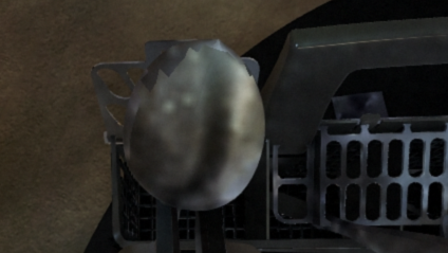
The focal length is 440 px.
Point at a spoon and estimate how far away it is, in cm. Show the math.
Location: (187, 124)
Endpoints: (142, 73), (249, 180)
Span in pixels = sqrt((249 - 142)^2 + (180 - 73)^2) = 151 px
Physical span: about 4.0 cm
Depth = focal length * physical span / span in pixels = 440 * 4.0 / 151 = 11.7 cm
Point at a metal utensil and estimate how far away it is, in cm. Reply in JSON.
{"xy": [425, 251], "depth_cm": 20.0}
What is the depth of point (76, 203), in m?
1.173
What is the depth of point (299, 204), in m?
0.328
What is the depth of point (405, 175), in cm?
27.2
